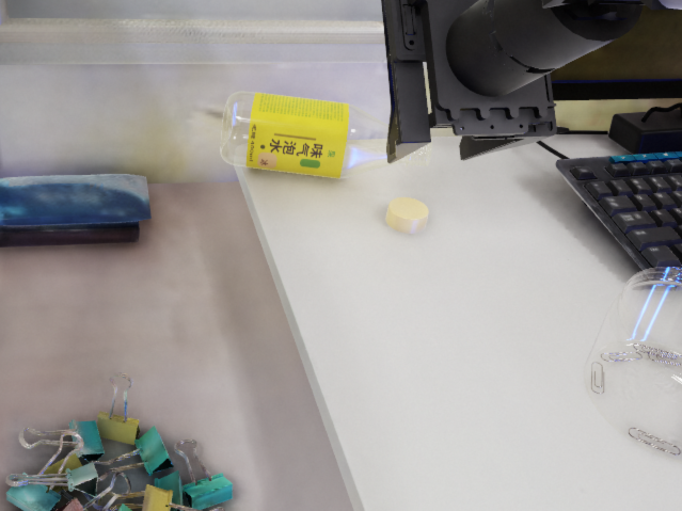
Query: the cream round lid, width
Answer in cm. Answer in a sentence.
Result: A grasp on the cream round lid requires a jaw opening of about 3.1 cm.
